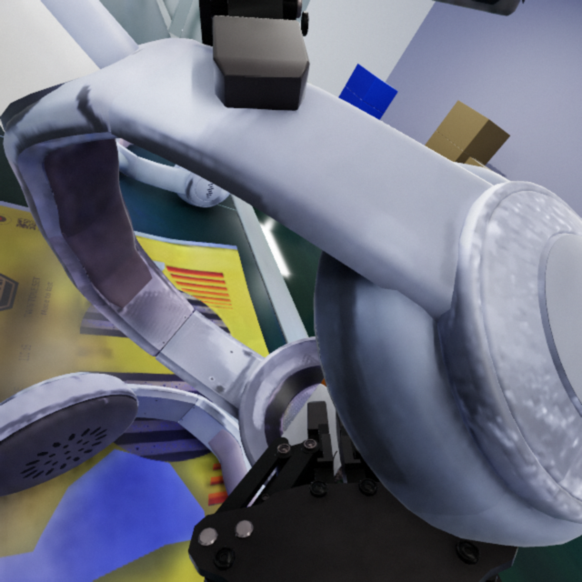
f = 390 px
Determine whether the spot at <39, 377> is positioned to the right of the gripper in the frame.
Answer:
No.
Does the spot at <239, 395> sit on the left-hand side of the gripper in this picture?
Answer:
Yes.
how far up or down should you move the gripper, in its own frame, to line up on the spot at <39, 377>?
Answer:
Move the gripper 57 millimetres down.
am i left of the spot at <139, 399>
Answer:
No.
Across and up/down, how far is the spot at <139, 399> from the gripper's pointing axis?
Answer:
Move 129 millimetres left and 62 millimetres down.
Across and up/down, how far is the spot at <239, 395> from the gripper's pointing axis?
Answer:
You'd move 46 millimetres left and 14 millimetres down.
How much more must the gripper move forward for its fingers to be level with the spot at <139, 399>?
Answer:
Approx. 86 millimetres.
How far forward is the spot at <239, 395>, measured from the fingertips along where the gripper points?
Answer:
Around 29 millimetres forward.
